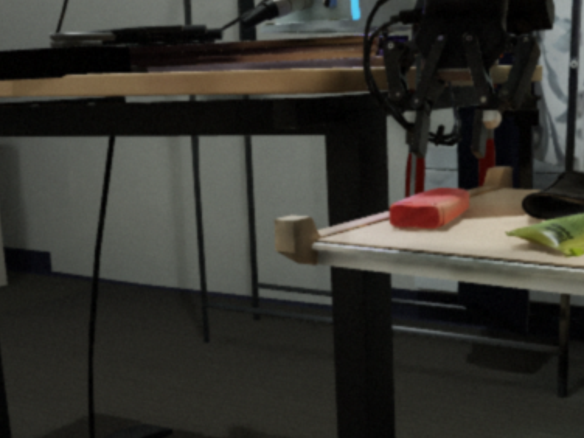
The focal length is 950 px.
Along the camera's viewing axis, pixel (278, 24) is 133.2 cm out.
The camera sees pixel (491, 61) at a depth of 83.8 cm.
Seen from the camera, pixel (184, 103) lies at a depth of 128.4 cm.
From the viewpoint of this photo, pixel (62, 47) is 115.2 cm away.
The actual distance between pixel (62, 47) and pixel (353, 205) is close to 38.8 cm.
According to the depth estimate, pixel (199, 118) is 127.4 cm from the camera.
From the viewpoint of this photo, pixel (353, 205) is 115.7 cm away.
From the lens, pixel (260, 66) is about 115.9 cm away.
